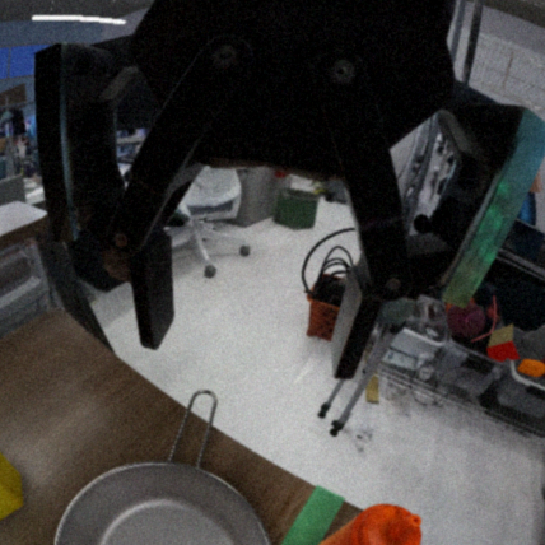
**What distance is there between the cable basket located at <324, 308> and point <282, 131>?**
1308 mm

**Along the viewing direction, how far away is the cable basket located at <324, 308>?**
1348 mm

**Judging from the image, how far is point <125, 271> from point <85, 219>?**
22 mm

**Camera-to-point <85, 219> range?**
85 mm

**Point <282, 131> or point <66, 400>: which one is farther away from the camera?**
point <66, 400>

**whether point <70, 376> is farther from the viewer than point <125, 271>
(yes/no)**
yes

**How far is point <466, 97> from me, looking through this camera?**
66 mm

